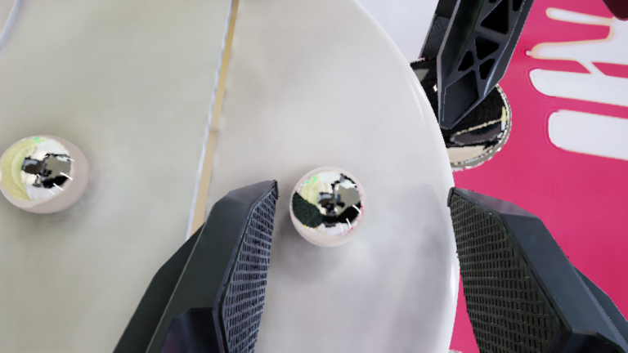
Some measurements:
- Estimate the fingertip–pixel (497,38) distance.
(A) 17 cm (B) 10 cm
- (B) 10 cm
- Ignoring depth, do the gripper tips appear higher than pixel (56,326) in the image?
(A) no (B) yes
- (B) yes
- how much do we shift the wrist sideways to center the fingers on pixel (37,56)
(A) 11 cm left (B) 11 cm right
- (A) 11 cm left
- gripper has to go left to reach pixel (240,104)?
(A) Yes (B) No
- (A) Yes
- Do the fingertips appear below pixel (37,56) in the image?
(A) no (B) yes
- (B) yes
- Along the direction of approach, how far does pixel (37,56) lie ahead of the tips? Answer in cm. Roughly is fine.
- 4 cm
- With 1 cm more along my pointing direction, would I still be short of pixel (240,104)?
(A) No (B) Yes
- (B) Yes
